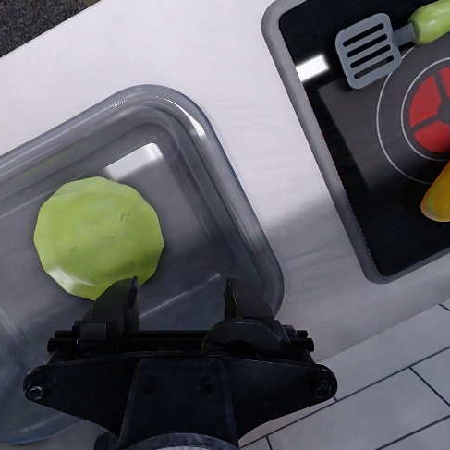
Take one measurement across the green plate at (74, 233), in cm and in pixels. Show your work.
Real size: about 9.7 cm
Edge pixels: (38, 254), (157, 218)
Size in the image = sqrt((157 - 38)^2 + (254 - 218)^2) = 124 px
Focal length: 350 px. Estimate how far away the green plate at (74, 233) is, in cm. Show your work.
Distance from the camera = focal length * real size / size in the image = 350 * 9.7 / 124 = 27.4 cm
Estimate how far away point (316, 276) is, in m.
0.241
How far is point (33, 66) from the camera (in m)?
0.199
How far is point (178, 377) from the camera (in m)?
0.101
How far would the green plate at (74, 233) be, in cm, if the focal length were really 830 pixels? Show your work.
Distance from the camera = focal length * real size / size in the image = 830 * 9.7 / 124 = 64.9 cm
